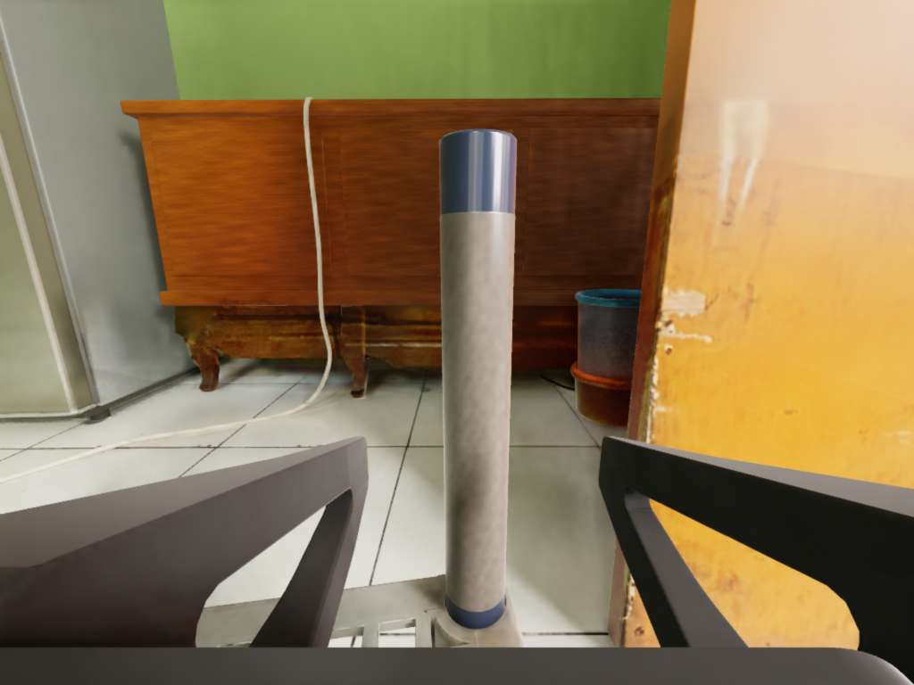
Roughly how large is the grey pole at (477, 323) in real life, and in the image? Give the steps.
Physical size ≈ 17.2 cm
Edges: (477, 129), (477, 628)
Size in the image = 628 − 129 = 499 px
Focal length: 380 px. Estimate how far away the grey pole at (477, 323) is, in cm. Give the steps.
Depth = focal length × physical size ÷ size in the image = 380 × 17.2 ÷ 499 = 13.1 cm
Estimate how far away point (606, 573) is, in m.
0.47
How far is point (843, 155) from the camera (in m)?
0.26
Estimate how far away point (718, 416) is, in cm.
30.9
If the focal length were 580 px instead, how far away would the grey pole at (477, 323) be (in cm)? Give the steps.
Depth = focal length × physical size ÷ size in the image = 580 × 17.2 ÷ 499 = 20.0 cm
